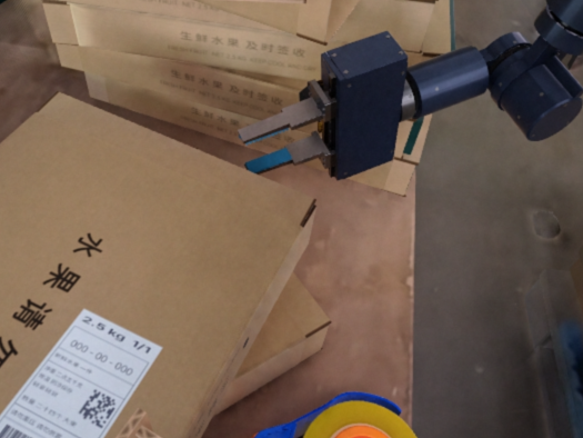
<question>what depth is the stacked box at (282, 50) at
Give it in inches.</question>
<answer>About 30.6 inches.</answer>
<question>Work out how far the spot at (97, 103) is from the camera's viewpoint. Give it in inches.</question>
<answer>37.5 inches from the camera.</answer>
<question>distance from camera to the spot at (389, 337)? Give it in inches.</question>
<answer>Roughly 29.6 inches.</answer>
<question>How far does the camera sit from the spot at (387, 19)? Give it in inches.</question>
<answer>Looks like 28.2 inches.</answer>
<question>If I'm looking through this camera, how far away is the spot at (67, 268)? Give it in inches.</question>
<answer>Approximately 20.2 inches.</answer>
